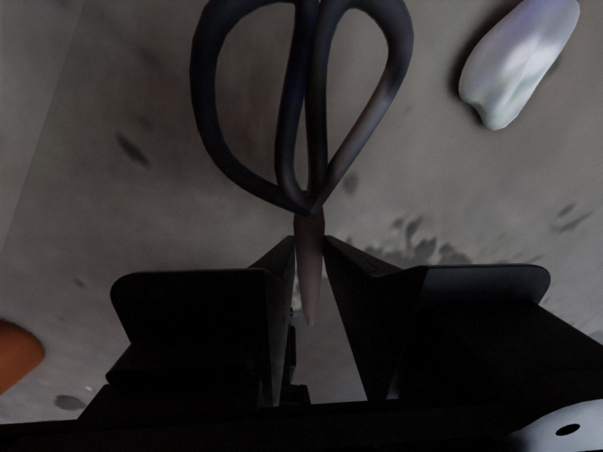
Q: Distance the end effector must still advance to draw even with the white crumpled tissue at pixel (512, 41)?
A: Approximately 4.1 centimetres.
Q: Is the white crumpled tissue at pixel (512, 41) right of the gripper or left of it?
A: Right.
